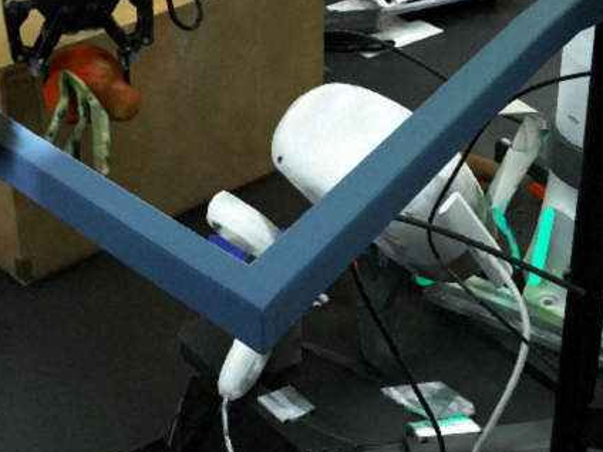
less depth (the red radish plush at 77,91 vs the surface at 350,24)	red radish plush at 77,91
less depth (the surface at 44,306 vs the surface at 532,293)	surface at 532,293
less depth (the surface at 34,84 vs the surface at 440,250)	surface at 440,250
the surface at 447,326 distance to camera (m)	1.19
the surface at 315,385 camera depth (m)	1.12
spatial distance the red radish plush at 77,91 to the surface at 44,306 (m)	0.29
